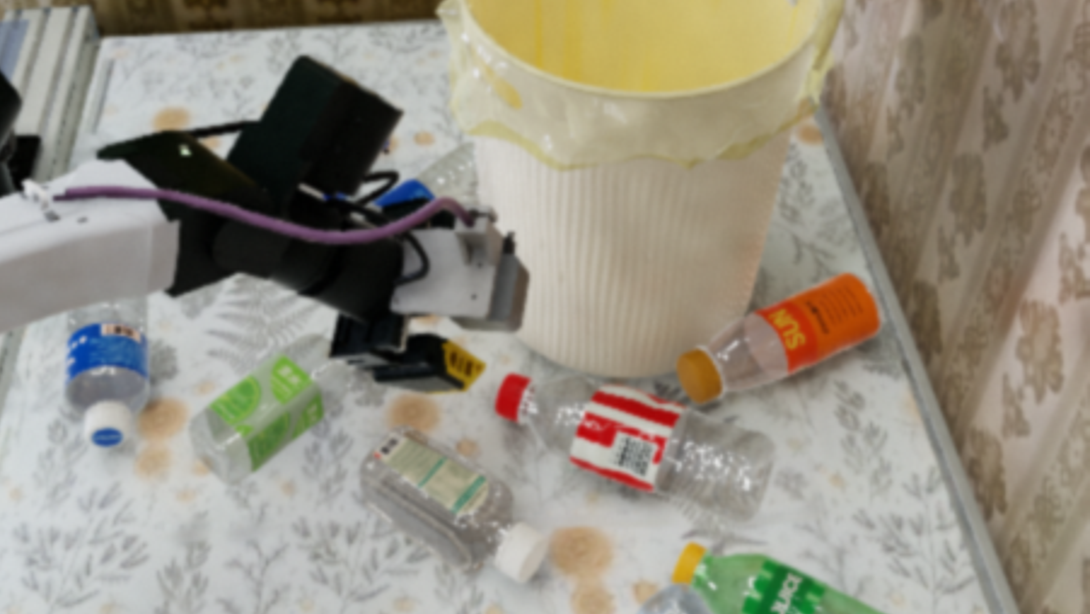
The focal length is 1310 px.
Determine the physical width of the clear rectangular bottle at <443, 487>. The breadth of the clear rectangular bottle at <443, 487> is about 6.9 cm.
Would you mind estimating how wide the plastic bottle at <663, 465> is? The plastic bottle at <663, 465> is approximately 6.9 cm in width.
Compute the real length of the plastic bottle at <663, 465>. Measured along its longest side, the plastic bottle at <663, 465> is about 18.6 cm.
I need the length of the clear rectangular bottle at <443, 487>. At its longest, the clear rectangular bottle at <443, 487> measures roughly 11.4 cm.
